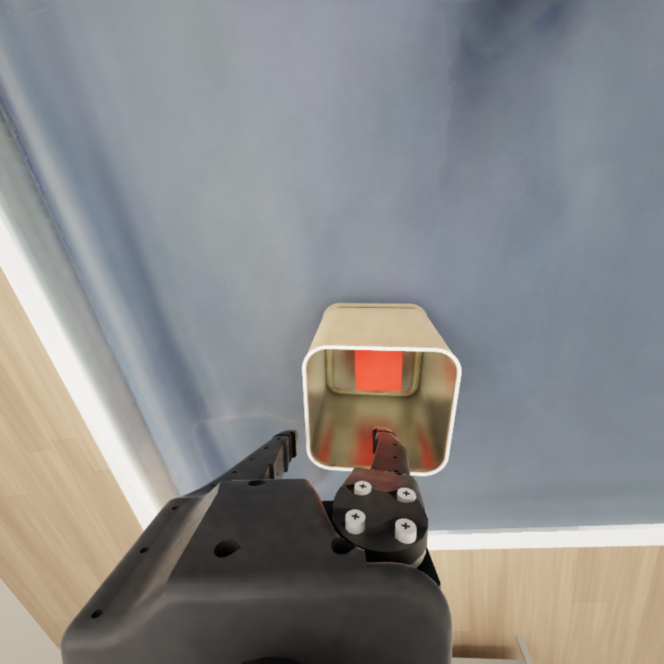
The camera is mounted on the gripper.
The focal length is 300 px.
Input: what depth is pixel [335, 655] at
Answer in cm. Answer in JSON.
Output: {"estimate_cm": 4.7}
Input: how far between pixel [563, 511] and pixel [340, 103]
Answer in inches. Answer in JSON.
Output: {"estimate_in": 14.1}
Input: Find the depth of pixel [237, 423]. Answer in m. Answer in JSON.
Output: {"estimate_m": 0.258}
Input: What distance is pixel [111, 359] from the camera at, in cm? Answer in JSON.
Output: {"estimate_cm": 23.4}
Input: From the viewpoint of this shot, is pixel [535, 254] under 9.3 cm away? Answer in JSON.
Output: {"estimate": false}
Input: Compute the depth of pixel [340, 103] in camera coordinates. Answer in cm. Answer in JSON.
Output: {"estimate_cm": 17.1}
